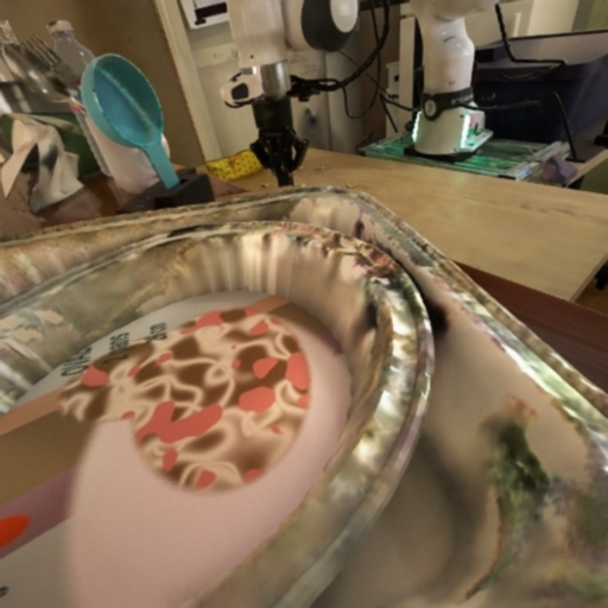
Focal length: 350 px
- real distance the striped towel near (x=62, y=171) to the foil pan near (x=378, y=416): 64.9 cm
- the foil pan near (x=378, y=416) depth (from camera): 10.4 cm
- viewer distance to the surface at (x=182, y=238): 22.2 cm
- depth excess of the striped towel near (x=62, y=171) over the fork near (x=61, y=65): 11.0 cm
